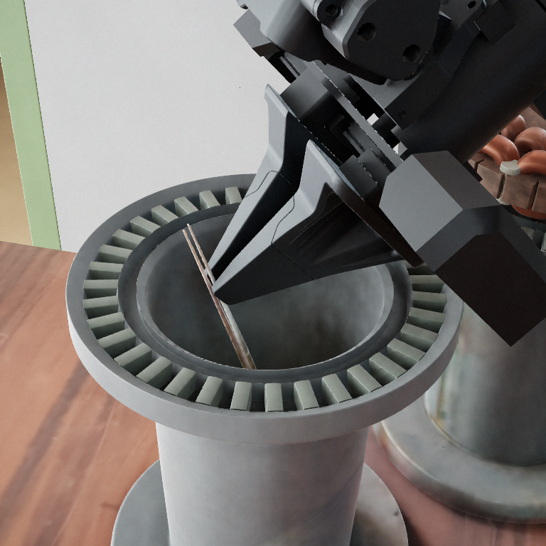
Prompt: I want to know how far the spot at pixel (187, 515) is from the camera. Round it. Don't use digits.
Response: Forty-one centimetres.

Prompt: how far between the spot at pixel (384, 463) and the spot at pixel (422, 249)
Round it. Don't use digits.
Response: Twenty-eight centimetres.

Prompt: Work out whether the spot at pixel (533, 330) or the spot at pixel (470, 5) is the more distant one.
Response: The spot at pixel (533, 330).

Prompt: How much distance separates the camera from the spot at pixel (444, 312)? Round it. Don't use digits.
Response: Thirty-seven centimetres.

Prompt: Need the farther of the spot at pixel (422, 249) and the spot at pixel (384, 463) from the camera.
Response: The spot at pixel (384, 463).

